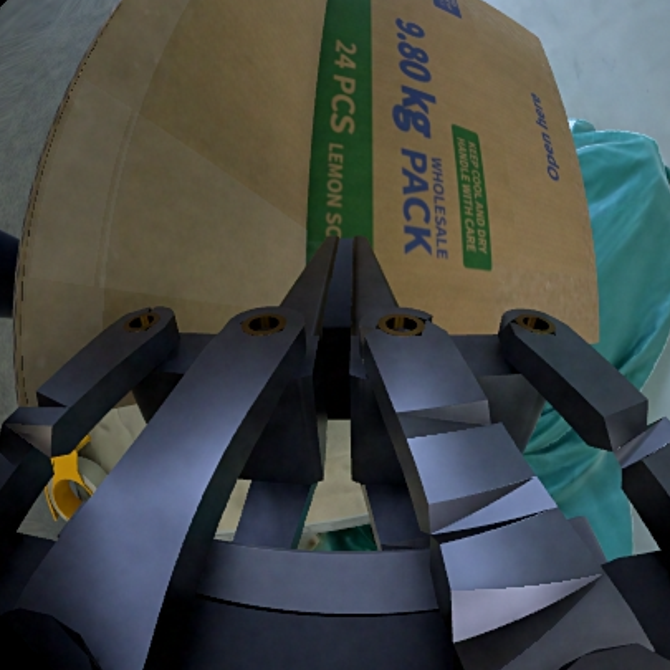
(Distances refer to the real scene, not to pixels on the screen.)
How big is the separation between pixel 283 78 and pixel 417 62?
0.143 meters

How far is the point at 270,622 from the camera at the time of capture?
16 mm

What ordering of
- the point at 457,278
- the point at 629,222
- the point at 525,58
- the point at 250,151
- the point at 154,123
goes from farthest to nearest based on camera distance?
the point at 629,222, the point at 525,58, the point at 457,278, the point at 250,151, the point at 154,123

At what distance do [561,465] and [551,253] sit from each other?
0.578 metres

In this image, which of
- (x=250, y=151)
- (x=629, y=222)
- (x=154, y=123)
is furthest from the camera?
(x=629, y=222)

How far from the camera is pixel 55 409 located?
0.026 metres

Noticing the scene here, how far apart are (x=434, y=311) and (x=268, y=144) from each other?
136 millimetres

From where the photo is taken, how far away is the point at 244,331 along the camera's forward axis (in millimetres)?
40

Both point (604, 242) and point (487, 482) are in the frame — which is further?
point (604, 242)

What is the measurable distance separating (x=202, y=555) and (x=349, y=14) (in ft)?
1.033

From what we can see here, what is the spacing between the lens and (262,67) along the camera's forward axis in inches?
4.38

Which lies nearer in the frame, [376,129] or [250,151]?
[250,151]

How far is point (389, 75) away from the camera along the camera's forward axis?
0.186 meters

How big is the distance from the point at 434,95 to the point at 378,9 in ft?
0.349

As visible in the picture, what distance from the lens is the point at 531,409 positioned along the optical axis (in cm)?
4.1

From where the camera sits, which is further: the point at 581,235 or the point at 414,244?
the point at 581,235

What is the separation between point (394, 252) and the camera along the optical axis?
189 millimetres

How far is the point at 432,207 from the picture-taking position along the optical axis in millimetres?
197

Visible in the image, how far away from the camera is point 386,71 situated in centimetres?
18.5

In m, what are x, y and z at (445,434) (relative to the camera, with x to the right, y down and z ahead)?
(0.009, 0.008, 0.024)

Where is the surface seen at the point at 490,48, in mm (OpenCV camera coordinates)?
(157, -302, 224)

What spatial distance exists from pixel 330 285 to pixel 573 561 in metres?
0.063

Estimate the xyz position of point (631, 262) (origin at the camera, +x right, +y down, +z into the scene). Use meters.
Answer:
(0.542, -0.125, 0.418)
